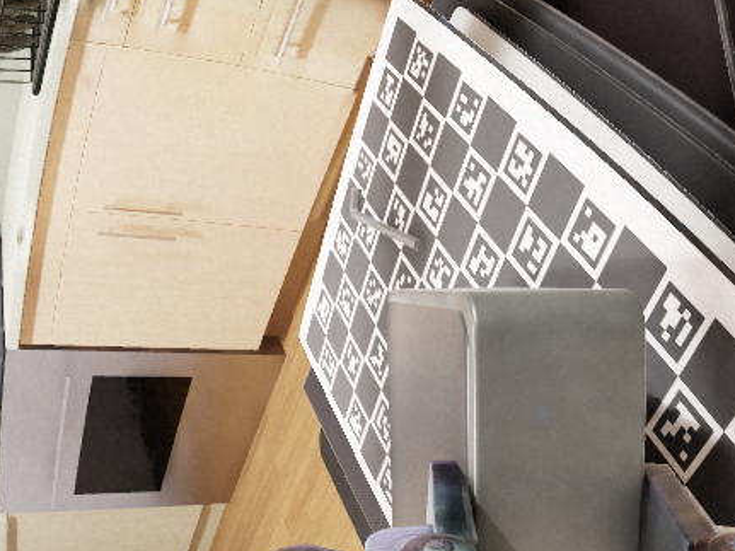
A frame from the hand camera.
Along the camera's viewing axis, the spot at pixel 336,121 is 2.0 metres out.
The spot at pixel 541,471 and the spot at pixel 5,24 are 2.0 metres apart.
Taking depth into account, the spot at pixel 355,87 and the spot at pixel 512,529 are 1.9 metres apart.
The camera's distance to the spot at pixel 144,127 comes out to 1.8 metres.
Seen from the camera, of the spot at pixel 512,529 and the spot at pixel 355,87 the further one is the spot at pixel 355,87.
